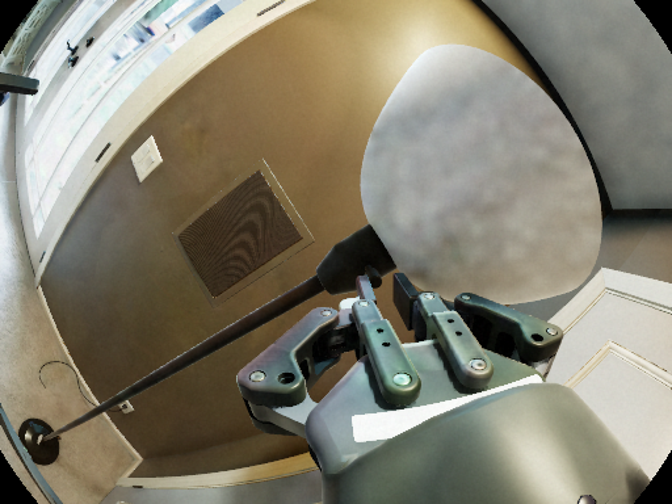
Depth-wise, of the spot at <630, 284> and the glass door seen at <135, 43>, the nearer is the spot at <630, 284>.
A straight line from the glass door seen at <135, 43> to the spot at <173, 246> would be 928 mm long.
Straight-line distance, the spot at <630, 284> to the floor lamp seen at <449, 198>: 599 mm.
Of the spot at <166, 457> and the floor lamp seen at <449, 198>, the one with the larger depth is the spot at <166, 457>.
